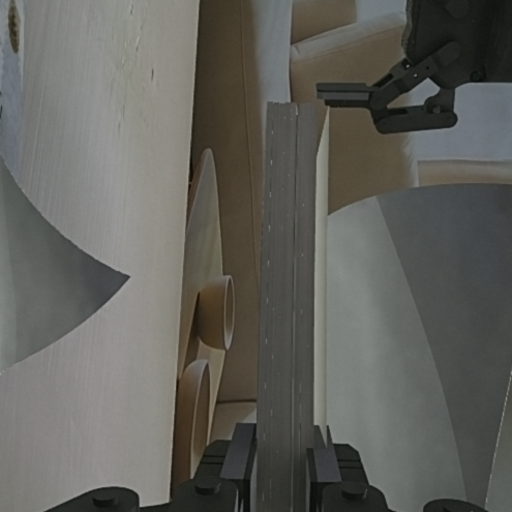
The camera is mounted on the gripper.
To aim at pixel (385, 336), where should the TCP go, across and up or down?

right 0.034 m, up 0.026 m

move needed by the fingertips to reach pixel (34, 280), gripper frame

left 0.082 m, up 0.045 m, forward 0.040 m

